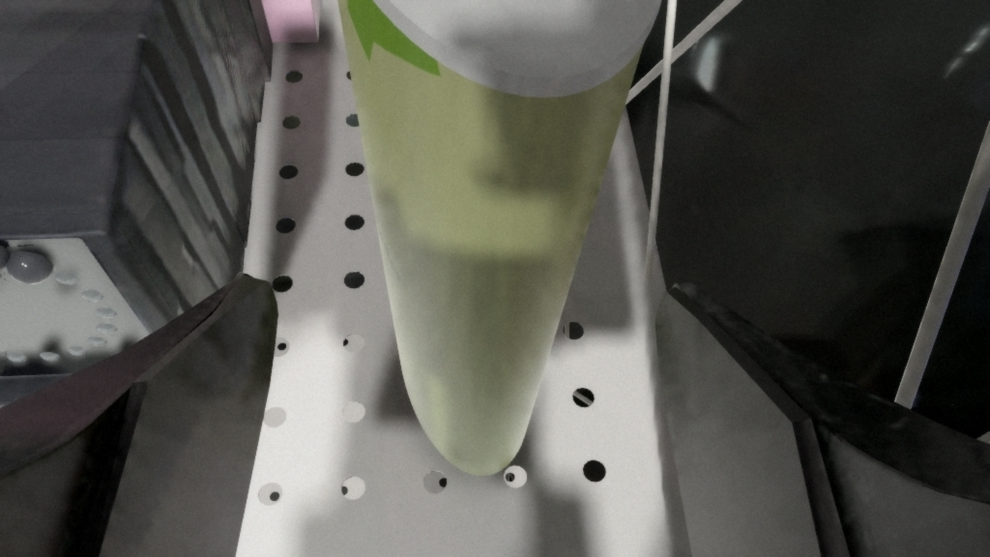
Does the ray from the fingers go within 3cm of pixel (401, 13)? no
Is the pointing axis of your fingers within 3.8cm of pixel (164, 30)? no
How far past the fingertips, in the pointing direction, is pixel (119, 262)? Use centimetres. approximately 3.6cm
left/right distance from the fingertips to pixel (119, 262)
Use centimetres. 8.5cm left
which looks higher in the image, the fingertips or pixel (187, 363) the fingertips
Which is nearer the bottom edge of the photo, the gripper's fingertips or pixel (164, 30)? the gripper's fingertips
